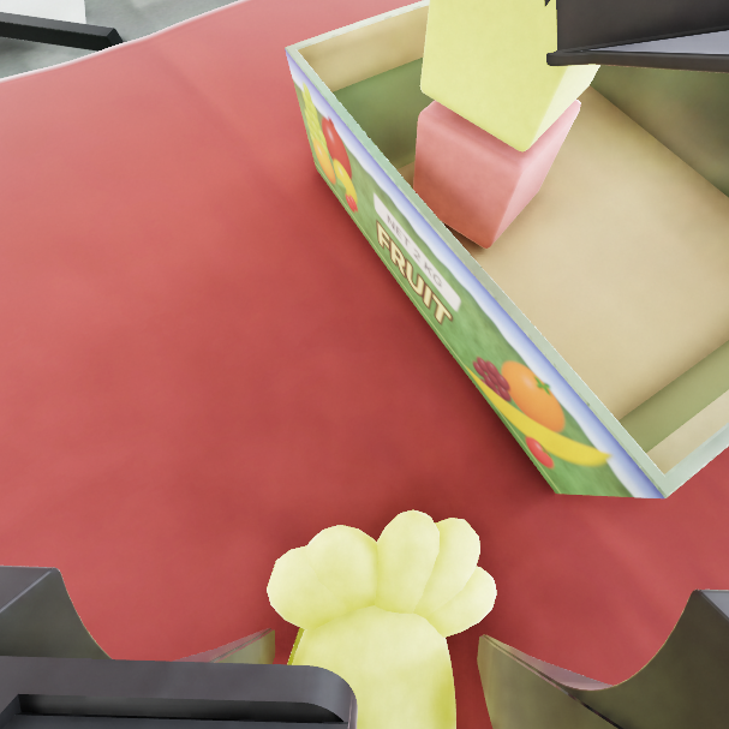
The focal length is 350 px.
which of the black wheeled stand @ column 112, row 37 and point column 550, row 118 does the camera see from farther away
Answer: the black wheeled stand @ column 112, row 37
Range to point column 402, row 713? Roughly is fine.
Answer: 11 centimeters
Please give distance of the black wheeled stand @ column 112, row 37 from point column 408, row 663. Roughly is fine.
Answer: 200 centimeters
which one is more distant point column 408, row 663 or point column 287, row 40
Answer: point column 287, row 40
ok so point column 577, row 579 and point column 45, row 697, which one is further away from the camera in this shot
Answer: point column 577, row 579
